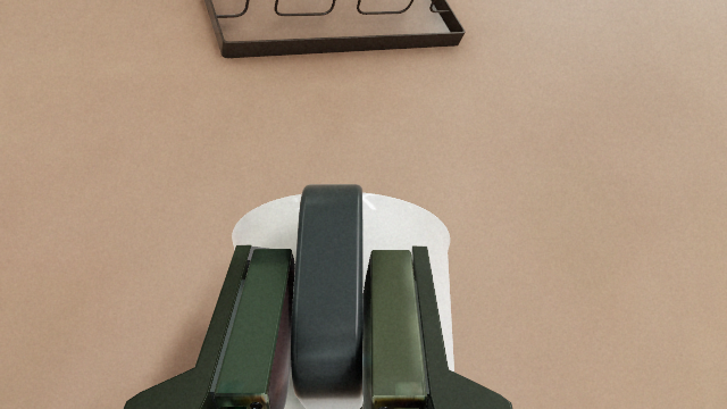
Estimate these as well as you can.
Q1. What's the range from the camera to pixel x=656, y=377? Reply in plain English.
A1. 0.340 m or so.

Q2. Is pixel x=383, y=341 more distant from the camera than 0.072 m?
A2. Yes

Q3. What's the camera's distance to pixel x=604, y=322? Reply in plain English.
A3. Pixel x=604, y=322 sits about 0.353 m away.

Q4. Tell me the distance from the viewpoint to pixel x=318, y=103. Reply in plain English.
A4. Somewhere near 0.392 m.

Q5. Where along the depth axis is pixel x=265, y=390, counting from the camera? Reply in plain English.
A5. 0.100 m or so.

